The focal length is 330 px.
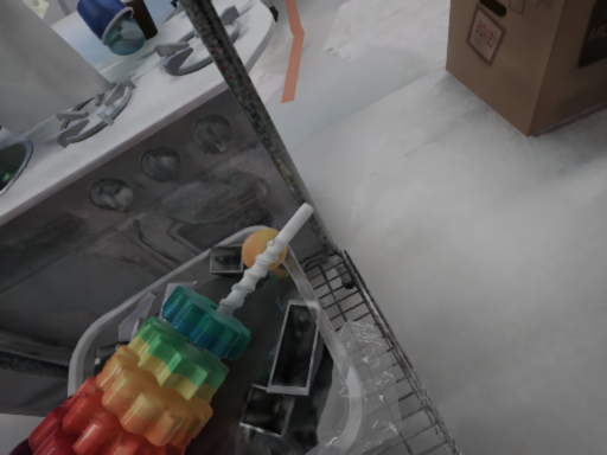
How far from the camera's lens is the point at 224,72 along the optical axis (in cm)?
29.6

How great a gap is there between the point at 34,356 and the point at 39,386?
0.420 ft

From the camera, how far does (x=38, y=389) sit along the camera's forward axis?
65.4cm

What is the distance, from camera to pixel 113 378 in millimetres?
317

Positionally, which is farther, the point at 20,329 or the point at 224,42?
the point at 20,329

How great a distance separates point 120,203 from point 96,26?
240 mm

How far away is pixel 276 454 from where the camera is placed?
350 millimetres

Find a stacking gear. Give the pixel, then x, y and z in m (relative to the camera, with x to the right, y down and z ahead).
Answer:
(168, 347), at (-0.131, 0.117, 0.322)

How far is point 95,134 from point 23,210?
0.120m

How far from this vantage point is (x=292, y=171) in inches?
15.90

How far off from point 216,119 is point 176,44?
0.132m

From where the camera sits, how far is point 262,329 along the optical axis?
43.3 cm

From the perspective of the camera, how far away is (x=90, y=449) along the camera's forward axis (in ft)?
0.945

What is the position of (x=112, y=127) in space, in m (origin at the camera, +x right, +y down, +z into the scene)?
(-0.234, -0.122, 0.405)

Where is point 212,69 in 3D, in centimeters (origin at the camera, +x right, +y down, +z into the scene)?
(-10.7, -18.7, 39.2)

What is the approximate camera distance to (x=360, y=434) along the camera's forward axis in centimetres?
31.4

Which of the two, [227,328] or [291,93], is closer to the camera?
[227,328]

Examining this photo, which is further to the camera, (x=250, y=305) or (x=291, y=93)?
(x=291, y=93)

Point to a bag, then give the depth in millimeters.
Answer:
[376,383], 339 millimeters
